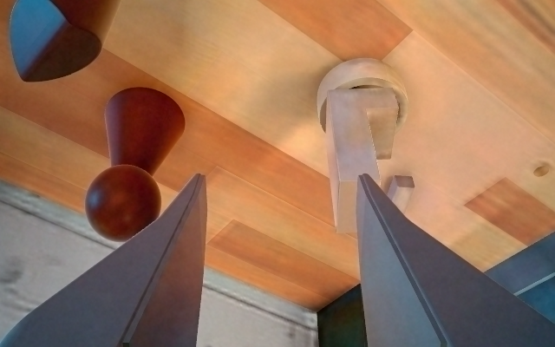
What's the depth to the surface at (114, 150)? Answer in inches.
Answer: 9.5in
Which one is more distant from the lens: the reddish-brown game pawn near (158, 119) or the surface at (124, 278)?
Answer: the reddish-brown game pawn near (158, 119)
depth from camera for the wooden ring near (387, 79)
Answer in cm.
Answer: 23.8cm
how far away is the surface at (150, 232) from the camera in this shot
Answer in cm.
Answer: 11.7cm
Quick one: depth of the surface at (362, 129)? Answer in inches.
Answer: 8.6in
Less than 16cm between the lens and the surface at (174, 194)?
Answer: no
